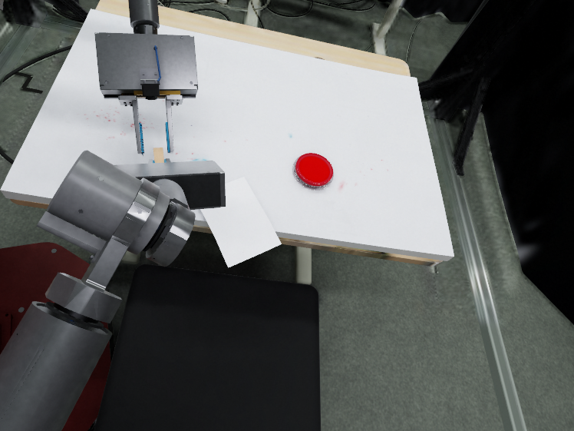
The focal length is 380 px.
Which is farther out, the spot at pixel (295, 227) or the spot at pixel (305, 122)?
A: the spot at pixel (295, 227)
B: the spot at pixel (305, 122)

B

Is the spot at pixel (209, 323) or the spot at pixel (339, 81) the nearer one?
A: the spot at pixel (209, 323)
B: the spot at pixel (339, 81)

A

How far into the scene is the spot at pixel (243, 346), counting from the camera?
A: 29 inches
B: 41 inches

A

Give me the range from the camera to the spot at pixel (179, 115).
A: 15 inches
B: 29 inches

B

